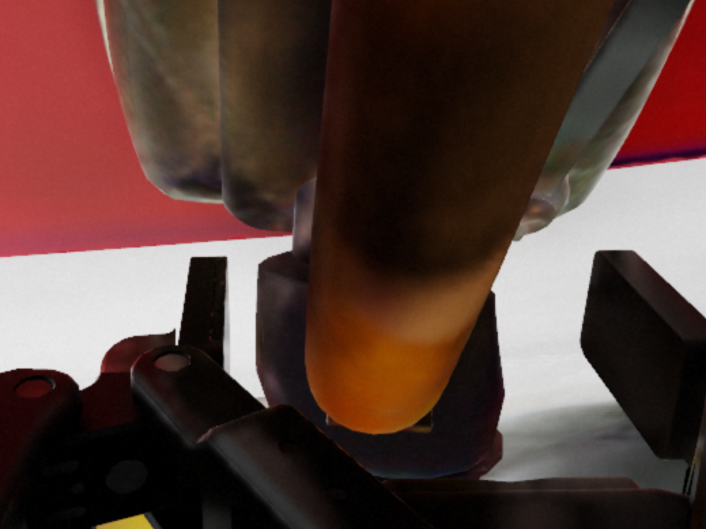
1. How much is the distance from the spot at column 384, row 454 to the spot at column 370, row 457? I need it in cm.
0.4
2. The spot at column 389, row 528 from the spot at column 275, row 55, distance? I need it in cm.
11.0
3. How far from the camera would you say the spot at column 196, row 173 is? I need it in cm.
21.3
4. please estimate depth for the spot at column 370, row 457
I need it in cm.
21.6
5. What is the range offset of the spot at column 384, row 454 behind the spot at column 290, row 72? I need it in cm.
4.0
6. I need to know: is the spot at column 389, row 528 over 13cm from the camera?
No
